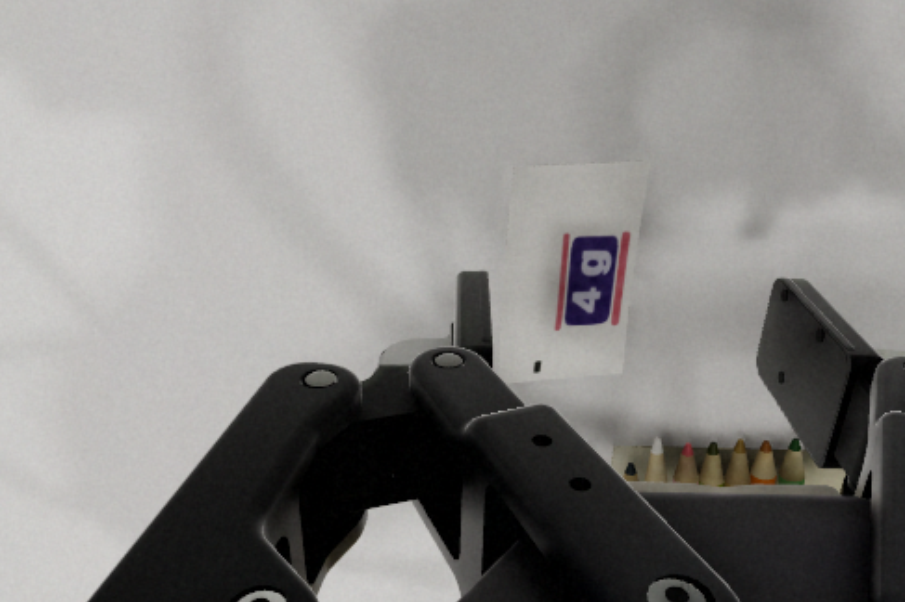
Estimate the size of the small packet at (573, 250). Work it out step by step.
Real span ≈ 5.9 cm
Edge pixels: (562, 378), (581, 163)
Span in pixels = sqrt((581 - 562)^2 + (378 - 163)^2) = 216 px
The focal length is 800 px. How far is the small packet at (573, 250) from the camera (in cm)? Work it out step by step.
Depth = focal length * real span / span in pixels = 800 * 5.9 / 216 = 21.9 cm
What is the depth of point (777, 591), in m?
0.084
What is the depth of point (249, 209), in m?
0.201
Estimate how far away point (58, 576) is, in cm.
25.3
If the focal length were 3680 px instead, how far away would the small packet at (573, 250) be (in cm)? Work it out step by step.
Depth = focal length * real span / span in pixels = 3680 * 5.9 / 216 = 100.5 cm
